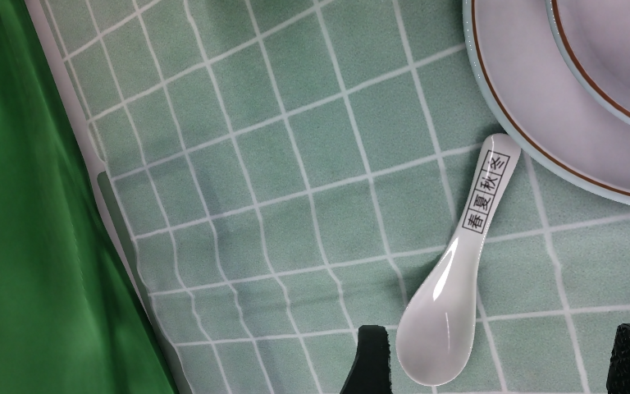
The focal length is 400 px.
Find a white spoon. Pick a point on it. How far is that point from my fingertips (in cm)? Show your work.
Where the fingertips would meet: at (495, 353), depth ≈ 11.0 cm
White spoon: at (435, 321), depth ≈ 22.1 cm
Forward = object depth - fingertip depth = 22.1 - 11.0 = 11.1 cm
Right of the fingertips ≈ 1.7 cm
Down from the fingertips ≈ 2.6 cm
Straight-line distance = √(forward² + right² + down²) = √(11.1² + 1.7² + 2.6²) = 11.5 cm
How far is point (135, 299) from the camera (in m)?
0.322
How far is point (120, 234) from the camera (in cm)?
31.4
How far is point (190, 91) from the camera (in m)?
0.256
